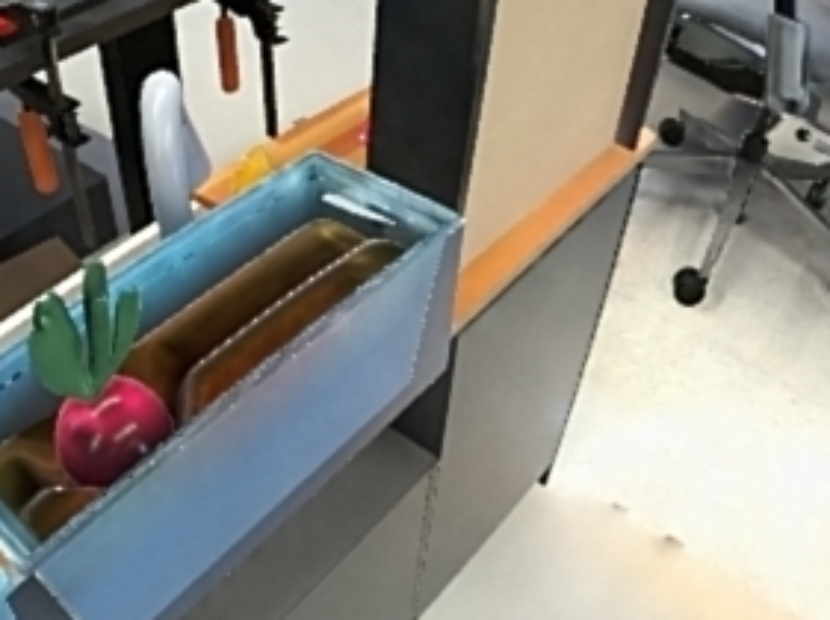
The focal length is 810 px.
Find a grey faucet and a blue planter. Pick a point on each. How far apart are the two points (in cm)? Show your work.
Grey faucet: at (178, 143), depth ~ 38.5 cm
Blue planter: at (255, 279), depth ~ 40.1 cm
Gap across the image ~ 7.8 cm
Depth gap = 40.1 - 38.5 = 1.6 cm
Straight-line distance = sqrt(gap across the image**2 + depth gap**2) = sqrt(7.8**2 + 1.6**2) = 8.0 cm
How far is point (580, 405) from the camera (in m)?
1.28
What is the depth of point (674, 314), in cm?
144.2
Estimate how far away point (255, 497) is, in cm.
39.5
